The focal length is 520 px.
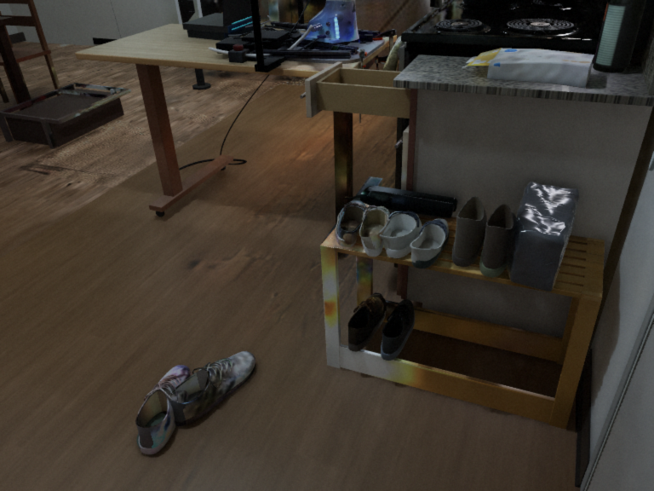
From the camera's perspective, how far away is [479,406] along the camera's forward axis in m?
1.533

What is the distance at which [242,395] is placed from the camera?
63.06 inches

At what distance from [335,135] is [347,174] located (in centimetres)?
16.5

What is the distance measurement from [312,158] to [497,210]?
1911mm

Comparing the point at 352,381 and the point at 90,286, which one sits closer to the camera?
the point at 352,381

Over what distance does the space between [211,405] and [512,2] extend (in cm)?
172.3

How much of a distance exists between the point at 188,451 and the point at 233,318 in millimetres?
557

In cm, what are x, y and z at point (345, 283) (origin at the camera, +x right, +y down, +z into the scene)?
(7.2, 14.9, 206.0)

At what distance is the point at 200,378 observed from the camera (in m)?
1.583

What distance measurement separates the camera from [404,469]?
1.372 m

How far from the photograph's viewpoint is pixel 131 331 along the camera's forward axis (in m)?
1.873

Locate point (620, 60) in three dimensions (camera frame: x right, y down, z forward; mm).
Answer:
(748, -472, 1331)

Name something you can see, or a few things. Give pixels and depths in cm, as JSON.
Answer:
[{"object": "brown boot", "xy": [490, 257], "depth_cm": 127.2}, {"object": "dark grey box", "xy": [551, 224], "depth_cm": 121.3}, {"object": "counter drawer", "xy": [375, 95], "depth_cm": 150.2}, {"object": "grey sneaker", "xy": [226, 378], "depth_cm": 158.5}, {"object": "dark bottle", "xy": [614, 49], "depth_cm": 132.2}]

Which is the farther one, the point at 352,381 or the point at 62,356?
the point at 62,356

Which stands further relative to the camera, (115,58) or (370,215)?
(115,58)

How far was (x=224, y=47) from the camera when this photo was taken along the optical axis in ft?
6.488

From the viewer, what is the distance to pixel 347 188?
85.20 inches

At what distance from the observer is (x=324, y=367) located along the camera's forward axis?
168.6cm
